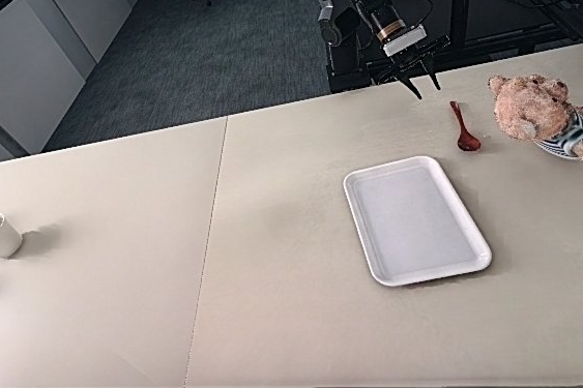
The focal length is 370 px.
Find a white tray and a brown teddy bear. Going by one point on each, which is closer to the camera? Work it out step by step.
White tray: at (436, 244), depth ≈ 64.7 cm
Brown teddy bear: at (538, 106), depth ≈ 58.8 cm
Compare the depths: 58.8 < 64.7
Closer: brown teddy bear
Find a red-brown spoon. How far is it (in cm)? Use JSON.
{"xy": [474, 144], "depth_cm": 76.1}
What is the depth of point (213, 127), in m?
1.083
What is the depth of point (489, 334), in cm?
53.7
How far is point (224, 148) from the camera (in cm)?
100.4
